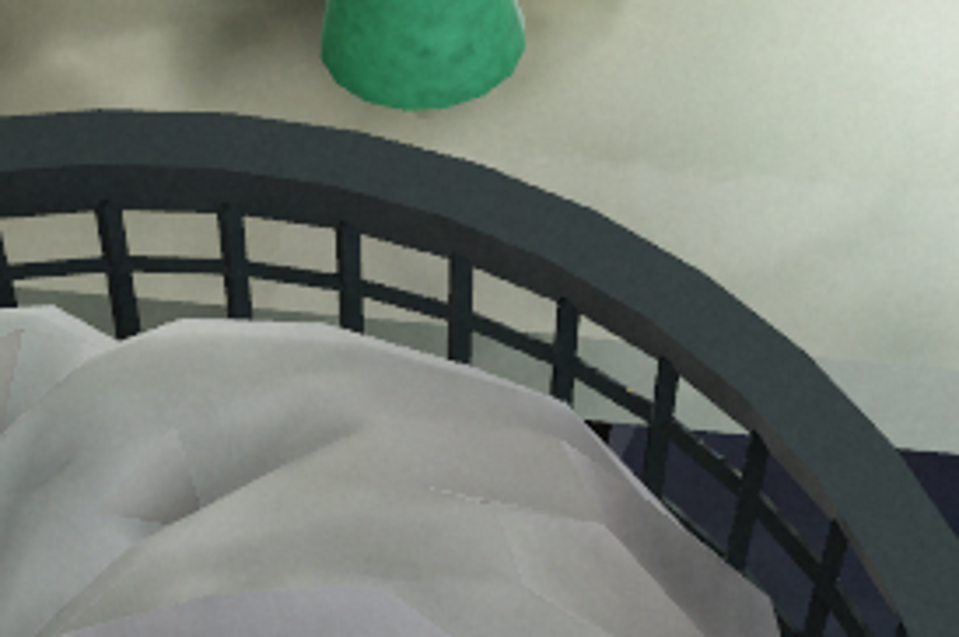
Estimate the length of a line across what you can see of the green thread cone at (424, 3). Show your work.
Real size ~ 6.1 cm
Opposite edges: (326, 3), (517, 3)
Size in pixels = 517 - 326 = 191 px
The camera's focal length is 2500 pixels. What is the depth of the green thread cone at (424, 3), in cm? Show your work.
Depth = focal length * real size / size in pixels = 2500 * 6.1 / 191 = 79.8 cm
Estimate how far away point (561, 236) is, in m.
0.61
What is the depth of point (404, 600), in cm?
47.6
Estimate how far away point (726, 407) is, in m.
0.60
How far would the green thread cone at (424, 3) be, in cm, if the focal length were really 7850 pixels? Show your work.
Depth = focal length * real size / size in pixels = 7850 * 6.1 / 191 = 250.7 cm
